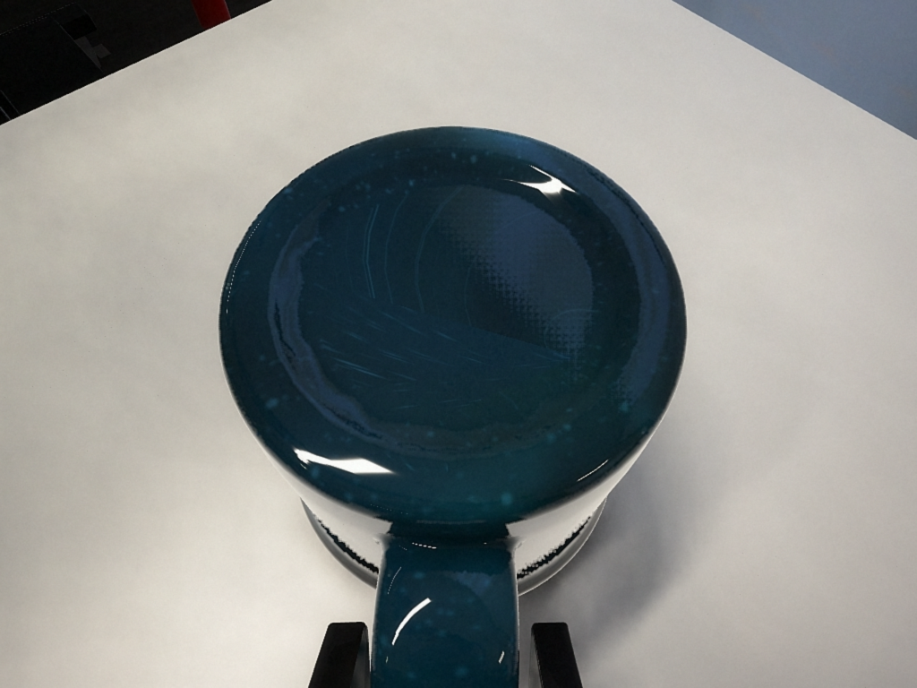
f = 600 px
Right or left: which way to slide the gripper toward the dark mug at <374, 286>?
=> left
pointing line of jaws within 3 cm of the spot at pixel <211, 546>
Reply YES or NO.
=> NO
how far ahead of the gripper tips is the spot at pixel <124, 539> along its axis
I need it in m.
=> 0.062
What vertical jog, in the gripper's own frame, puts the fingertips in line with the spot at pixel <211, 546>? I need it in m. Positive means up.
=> -0.020
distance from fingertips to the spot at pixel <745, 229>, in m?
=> 0.205
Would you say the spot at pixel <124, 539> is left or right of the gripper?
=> left
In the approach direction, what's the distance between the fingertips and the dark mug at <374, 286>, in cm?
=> 2.5
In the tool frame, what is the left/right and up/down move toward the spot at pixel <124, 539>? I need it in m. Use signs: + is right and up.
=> (-0.101, -0.019)
